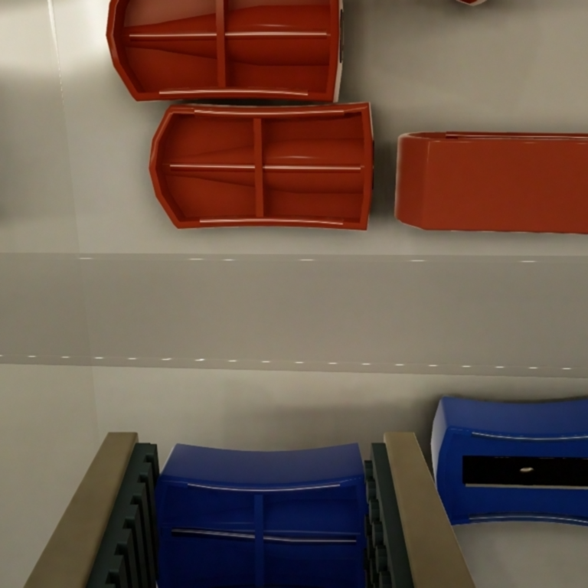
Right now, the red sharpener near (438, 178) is 2.1 inches from the gripper tips.
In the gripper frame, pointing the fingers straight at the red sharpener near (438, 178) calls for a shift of 1.0 inches to the right and 1.7 inches up.
